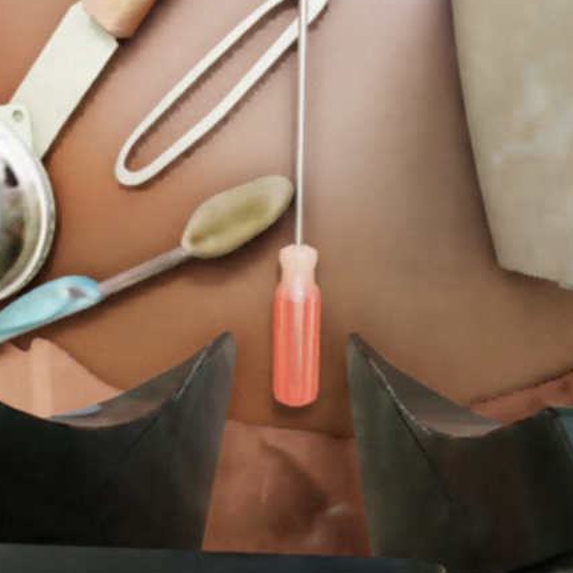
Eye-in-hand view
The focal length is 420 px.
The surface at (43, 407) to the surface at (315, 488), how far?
11.5 cm
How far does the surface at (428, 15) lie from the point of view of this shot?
14.0 cm
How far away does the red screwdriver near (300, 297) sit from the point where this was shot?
14.5 cm
